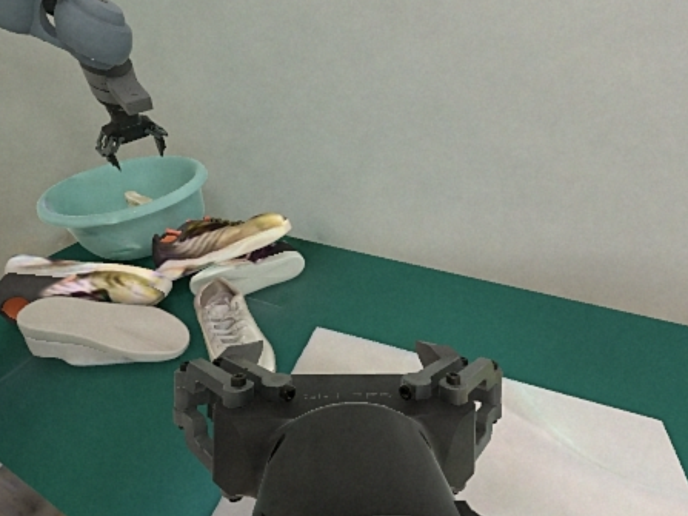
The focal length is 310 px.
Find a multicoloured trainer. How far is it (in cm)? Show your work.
Position in the image: (193, 242)
Endpoints: (152, 260), (278, 214)
Span in pixels = sqrt((278 - 152)^2 + (260 - 214)^2) = 134 px
True span ≈ 27.0 cm
Distance from the camera = focal length * true span / span in pixels = 310 * 27.0 / 134 = 62.5 cm
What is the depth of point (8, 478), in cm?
81.9
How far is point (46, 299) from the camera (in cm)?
50.0
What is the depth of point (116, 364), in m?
0.522
